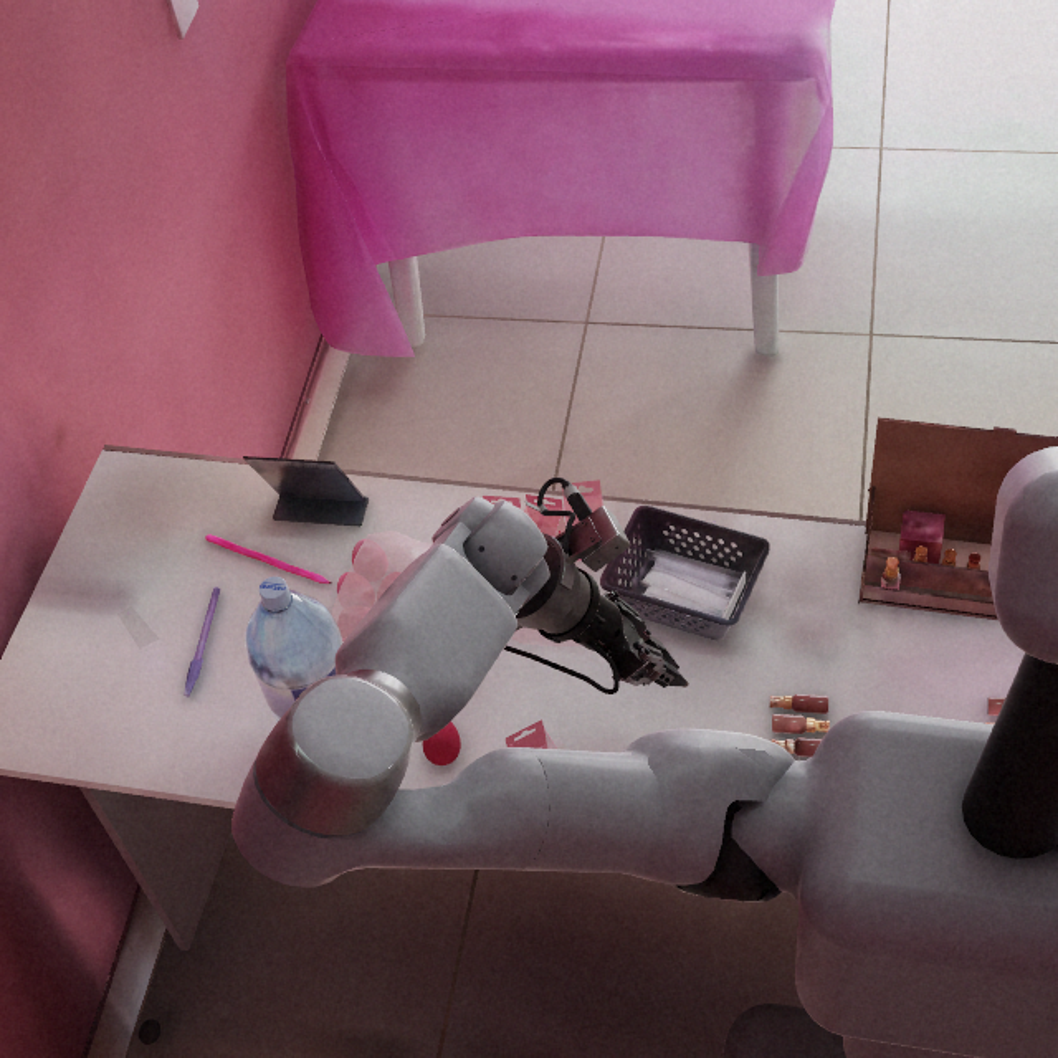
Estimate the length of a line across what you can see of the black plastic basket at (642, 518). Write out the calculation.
True size ≈ 12.3 cm
Edges: (666, 626), (698, 519)
Size in pixels = √((698 - 666)² + (626 - 519)²) = 112 px
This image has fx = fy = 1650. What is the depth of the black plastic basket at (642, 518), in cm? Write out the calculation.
Distance = focal length × true size / size in pixels = 1650 × 12.3 / 112 = 181.2 cm
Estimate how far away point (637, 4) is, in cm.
265.2
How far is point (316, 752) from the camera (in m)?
1.061
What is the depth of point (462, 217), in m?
2.827
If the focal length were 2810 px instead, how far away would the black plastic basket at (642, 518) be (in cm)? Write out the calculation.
Distance = focal length × true size / size in pixels = 2810 × 12.3 / 112 = 308.6 cm
